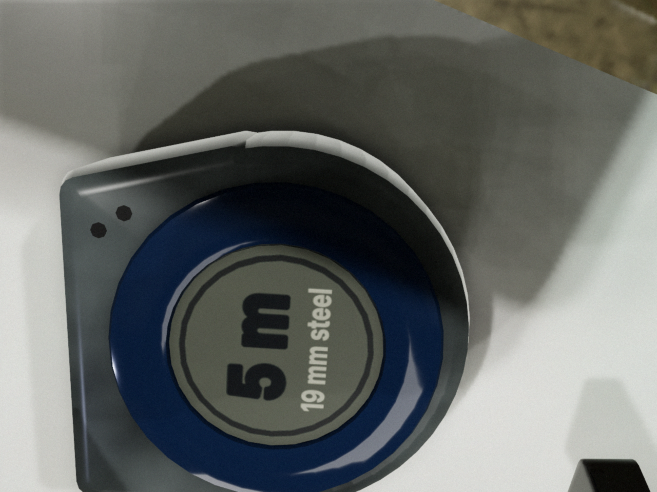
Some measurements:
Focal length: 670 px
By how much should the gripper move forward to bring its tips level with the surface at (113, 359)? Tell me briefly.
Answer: 1.0 cm more.
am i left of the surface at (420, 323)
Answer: yes
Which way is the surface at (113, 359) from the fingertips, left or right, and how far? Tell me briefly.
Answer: Roughly 2.5 cm to the left.
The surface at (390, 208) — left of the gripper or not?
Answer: no
